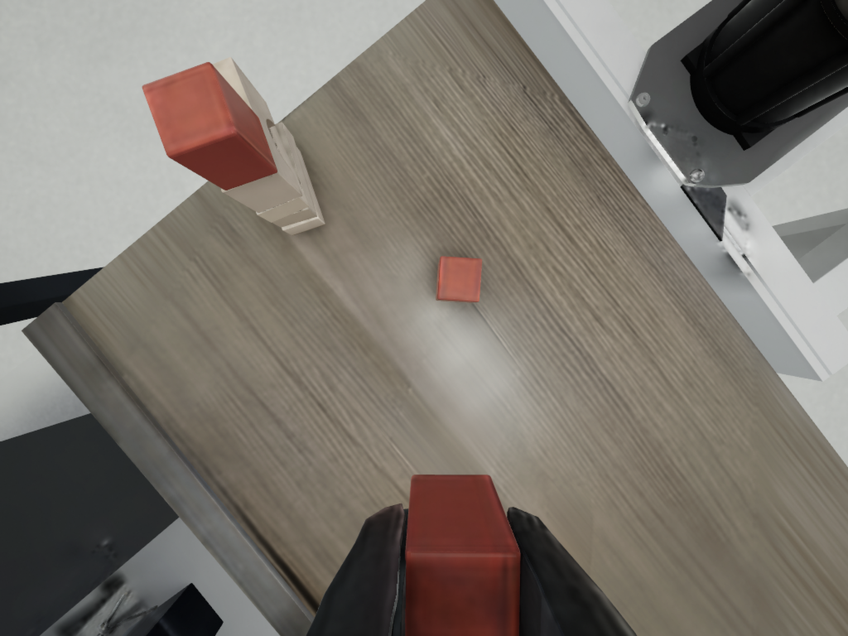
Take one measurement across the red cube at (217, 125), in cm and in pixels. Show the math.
Actual size ≈ 4.3 cm
Edge pixels: (163, 145), (254, 112)
Size in pixels = √((254 − 163)² + (145 − 112)²) = 97 px
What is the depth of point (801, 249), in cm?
34.0
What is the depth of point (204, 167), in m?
0.114
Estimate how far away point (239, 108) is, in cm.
11.3
